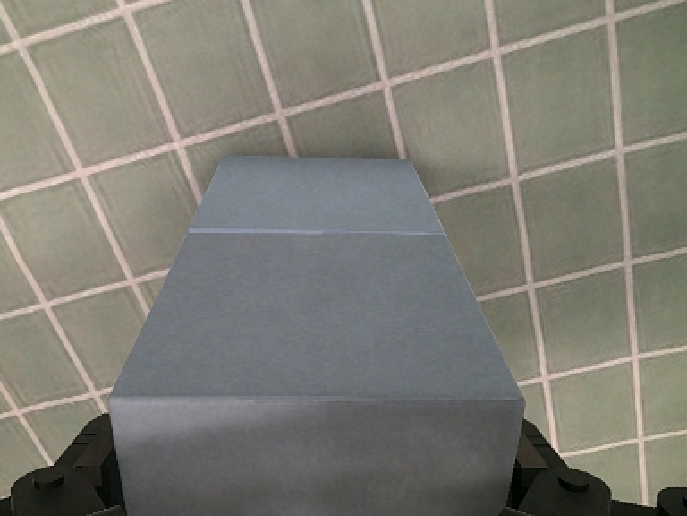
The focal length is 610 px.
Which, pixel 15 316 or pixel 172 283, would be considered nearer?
pixel 172 283

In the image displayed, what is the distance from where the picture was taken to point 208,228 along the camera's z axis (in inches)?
6.44

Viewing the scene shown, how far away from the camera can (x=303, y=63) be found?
21.4cm

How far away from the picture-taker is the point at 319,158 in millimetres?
226

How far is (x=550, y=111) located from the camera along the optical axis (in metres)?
0.226

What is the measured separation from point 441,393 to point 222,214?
0.302 ft

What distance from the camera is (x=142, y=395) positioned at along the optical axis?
0.101 metres

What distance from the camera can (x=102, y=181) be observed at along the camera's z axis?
22.8 centimetres

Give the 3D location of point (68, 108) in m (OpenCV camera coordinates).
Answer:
(-0.098, -0.054, 0.215)

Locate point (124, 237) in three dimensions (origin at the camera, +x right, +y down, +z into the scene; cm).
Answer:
(-8.6, -0.8, 23.8)

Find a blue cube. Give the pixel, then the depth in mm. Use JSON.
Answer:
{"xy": [374, 205], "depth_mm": 184}

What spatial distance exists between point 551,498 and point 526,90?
0.158 m

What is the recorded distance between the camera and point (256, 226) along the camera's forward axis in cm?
16.6

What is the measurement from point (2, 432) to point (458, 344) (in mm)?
250

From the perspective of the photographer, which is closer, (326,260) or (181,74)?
(326,260)

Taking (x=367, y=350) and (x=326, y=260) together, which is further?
(x=326, y=260)

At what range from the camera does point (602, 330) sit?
0.267 meters

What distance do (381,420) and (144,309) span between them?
17.4cm
